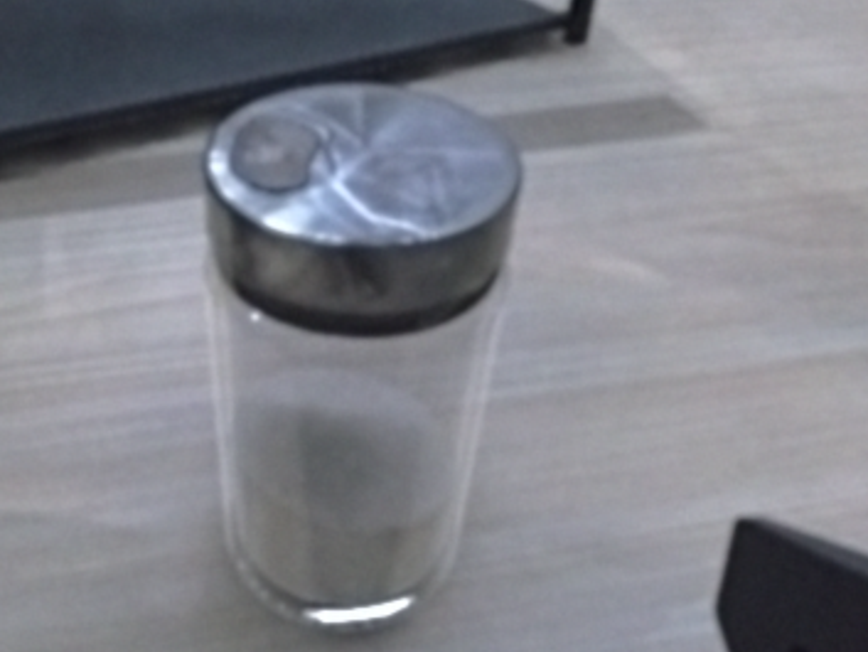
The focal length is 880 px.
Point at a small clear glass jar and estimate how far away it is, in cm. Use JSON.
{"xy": [377, 483], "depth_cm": 16.7}
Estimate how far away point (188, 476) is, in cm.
23.6
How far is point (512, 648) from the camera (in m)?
0.20
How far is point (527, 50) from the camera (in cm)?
44.6
